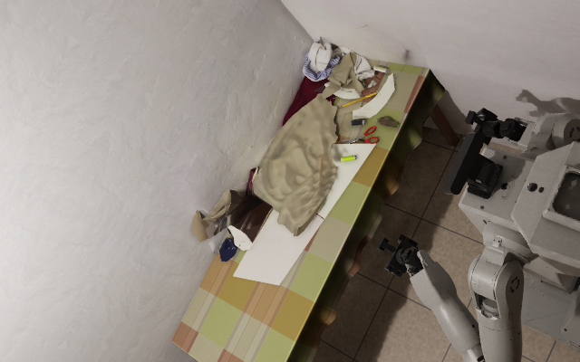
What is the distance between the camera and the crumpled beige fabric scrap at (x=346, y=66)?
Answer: In this image, the depth of the crumpled beige fabric scrap at (x=346, y=66) is roughly 263 centimeters.
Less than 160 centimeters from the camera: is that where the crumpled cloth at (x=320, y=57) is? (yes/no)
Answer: No.
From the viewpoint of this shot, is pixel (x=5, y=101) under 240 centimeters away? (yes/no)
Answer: Yes.
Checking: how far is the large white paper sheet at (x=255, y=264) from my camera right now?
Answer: From the lens, the large white paper sheet at (x=255, y=264) is about 256 centimeters away.
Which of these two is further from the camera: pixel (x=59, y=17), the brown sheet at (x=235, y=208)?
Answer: Between pixel (x=59, y=17) and the brown sheet at (x=235, y=208), the greater distance from the camera belongs to the brown sheet at (x=235, y=208).
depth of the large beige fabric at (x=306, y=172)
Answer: The distance between the camera and the large beige fabric at (x=306, y=172) comes out to 258 centimeters.
